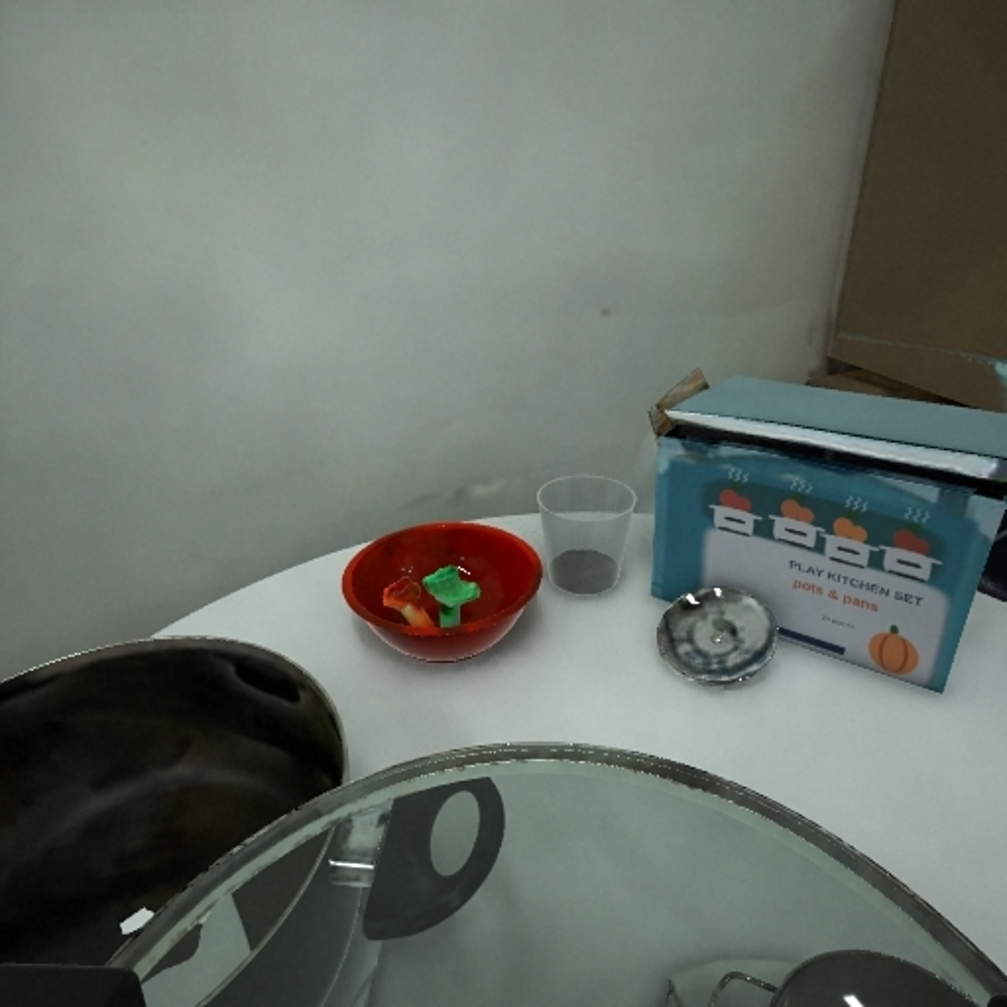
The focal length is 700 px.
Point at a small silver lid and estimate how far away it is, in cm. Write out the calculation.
Location: (714, 642)
Opposite edges: (656, 636), (778, 636)
Size in pixels = 778 − 656 = 122 px
Real size ≈ 9.2 cm
Distance from the camera = focal length × real size ÷ size in pixels = 700 × 9.2 ÷ 122 = 52.8 cm
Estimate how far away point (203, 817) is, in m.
0.428
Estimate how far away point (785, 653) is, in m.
0.563
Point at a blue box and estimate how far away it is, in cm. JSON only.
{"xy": [762, 484], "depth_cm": 53.1}
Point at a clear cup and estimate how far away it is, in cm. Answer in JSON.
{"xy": [575, 530], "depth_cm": 59.6}
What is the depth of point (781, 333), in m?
1.098
